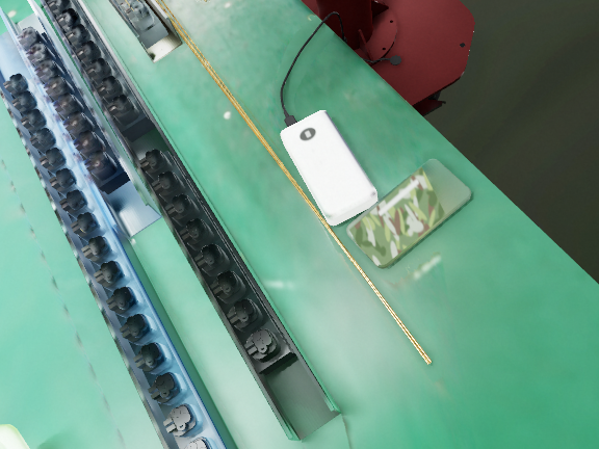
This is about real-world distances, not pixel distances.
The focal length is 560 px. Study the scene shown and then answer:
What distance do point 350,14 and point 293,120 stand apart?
648 mm

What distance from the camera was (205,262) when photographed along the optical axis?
2.211ft

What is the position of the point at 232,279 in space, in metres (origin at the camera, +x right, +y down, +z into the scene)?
(-0.080, 0.065, 0.660)

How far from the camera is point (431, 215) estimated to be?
0.704 meters

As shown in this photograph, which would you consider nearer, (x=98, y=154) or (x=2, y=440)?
(x=2, y=440)

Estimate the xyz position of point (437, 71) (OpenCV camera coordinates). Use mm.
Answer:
(338, -376, 1374)

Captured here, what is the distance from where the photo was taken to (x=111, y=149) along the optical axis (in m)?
0.810

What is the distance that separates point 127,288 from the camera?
2.261 feet

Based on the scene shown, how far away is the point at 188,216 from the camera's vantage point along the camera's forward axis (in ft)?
2.354

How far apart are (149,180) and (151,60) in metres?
0.240

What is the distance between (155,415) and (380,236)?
0.346 meters

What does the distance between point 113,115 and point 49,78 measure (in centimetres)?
13.9

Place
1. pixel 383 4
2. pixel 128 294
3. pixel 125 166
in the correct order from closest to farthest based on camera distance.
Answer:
pixel 128 294 < pixel 125 166 < pixel 383 4

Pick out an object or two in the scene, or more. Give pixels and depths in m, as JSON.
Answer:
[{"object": "long blue rail", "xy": [55, 167], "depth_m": 0.789}, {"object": "phone", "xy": [393, 226], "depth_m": 0.707}, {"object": "short blue grey rail", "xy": [41, 38], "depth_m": 0.896}, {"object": "black rail", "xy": [292, 404], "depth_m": 0.655}, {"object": "white power bank", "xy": [310, 136], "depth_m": 0.756}]

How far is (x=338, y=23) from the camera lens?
133.9 cm

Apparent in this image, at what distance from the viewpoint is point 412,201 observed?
71.6cm

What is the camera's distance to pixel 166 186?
0.727 metres

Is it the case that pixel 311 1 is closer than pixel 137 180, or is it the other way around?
pixel 137 180
